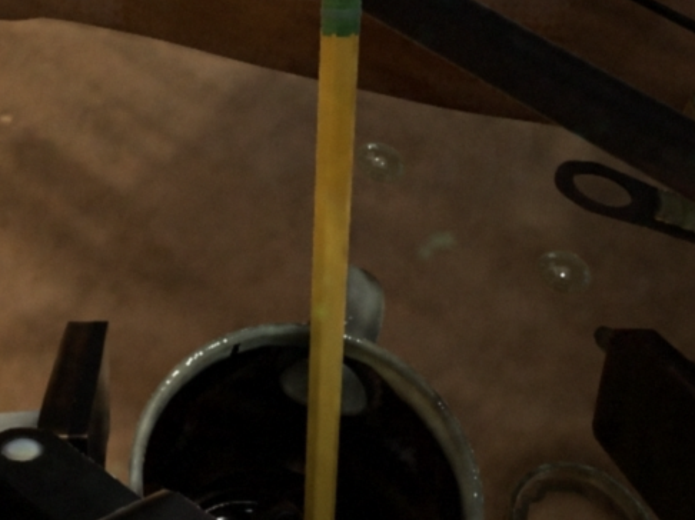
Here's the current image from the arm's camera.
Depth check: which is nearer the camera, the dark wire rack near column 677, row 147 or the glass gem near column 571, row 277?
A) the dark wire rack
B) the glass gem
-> A
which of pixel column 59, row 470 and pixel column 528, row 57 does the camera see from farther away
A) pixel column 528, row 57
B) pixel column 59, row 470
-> A
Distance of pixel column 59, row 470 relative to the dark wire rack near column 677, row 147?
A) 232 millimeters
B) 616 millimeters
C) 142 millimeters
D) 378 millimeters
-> C
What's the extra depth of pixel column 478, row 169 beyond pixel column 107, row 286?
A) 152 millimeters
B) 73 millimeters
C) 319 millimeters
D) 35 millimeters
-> B
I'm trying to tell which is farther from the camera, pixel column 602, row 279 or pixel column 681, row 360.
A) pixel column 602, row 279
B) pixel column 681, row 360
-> A
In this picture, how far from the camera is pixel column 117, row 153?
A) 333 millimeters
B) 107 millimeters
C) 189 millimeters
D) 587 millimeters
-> A
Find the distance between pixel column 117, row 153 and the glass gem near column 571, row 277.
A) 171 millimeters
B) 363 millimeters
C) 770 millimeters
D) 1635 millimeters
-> A
